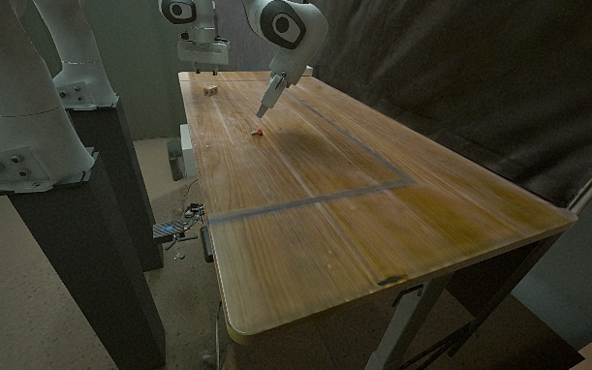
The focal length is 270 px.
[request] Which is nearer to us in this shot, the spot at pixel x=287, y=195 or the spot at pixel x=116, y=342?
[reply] the spot at pixel x=287, y=195
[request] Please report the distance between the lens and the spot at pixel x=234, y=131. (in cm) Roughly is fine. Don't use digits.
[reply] eighty-four centimetres
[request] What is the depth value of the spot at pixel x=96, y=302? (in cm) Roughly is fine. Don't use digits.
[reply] seventy-six centimetres
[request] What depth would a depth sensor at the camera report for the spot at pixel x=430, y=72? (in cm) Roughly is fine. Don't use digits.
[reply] eighty-eight centimetres
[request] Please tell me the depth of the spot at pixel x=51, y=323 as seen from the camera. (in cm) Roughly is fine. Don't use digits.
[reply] one hundred fifteen centimetres
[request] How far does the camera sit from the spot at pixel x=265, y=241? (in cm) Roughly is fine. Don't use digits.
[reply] forty-six centimetres
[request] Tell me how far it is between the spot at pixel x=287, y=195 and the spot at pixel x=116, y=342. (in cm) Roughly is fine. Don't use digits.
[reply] eighty-one centimetres
